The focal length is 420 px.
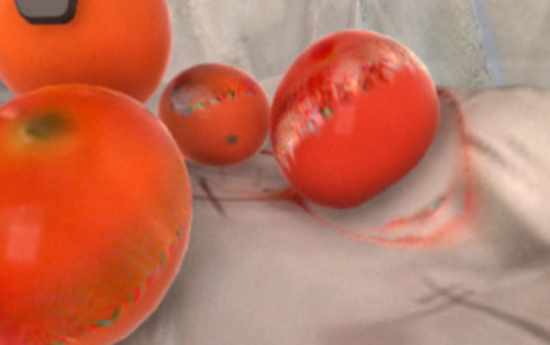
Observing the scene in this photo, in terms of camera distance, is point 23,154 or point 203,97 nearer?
point 23,154

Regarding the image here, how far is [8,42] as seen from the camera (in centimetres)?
7.9

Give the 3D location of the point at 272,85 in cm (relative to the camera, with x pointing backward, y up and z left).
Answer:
(-26.1, 5.4, 0.5)

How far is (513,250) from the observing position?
11.9 centimetres

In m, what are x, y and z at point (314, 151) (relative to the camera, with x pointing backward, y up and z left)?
(-0.133, 0.007, -0.009)

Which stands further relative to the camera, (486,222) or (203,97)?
(203,97)

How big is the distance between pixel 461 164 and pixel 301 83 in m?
0.047

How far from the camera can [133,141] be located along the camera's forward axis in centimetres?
6.3

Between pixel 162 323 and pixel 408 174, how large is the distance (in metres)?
0.089

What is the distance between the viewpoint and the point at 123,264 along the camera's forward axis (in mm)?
58

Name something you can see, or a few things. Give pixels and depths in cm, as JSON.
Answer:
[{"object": "tomato", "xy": [358, 135], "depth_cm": 13.0}]

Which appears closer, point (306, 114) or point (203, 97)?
point (306, 114)

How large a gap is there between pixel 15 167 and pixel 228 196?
0.097 metres

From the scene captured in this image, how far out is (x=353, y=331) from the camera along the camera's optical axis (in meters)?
0.092

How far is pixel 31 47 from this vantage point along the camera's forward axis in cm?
7.9

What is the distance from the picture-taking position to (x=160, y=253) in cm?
6.4

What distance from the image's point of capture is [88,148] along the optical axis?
0.057 metres
